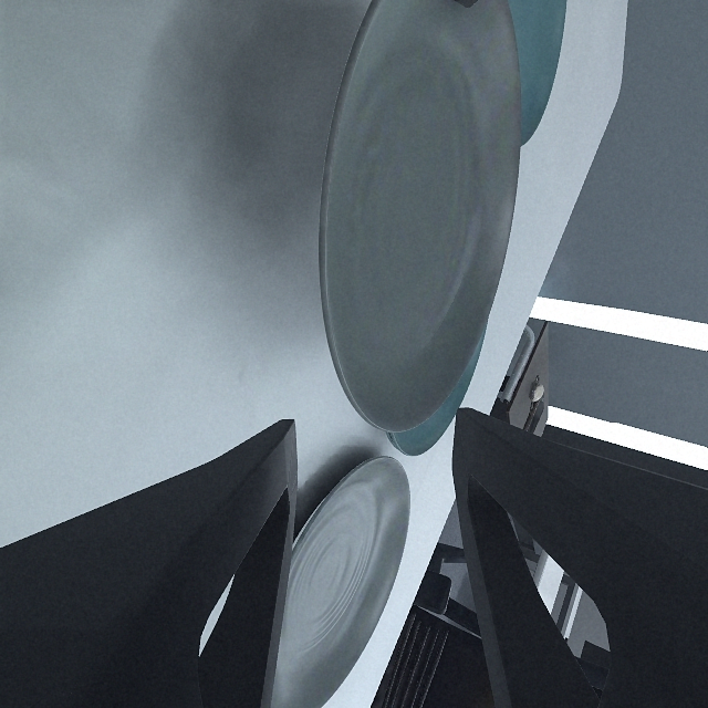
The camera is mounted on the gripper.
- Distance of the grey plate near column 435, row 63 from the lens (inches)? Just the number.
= 8.4
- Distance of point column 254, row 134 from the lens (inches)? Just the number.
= 9.1
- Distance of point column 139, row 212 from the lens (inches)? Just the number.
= 7.6
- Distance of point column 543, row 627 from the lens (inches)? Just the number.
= 3.2
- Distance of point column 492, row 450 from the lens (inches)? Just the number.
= 3.1
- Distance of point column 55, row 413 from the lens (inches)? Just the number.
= 7.2
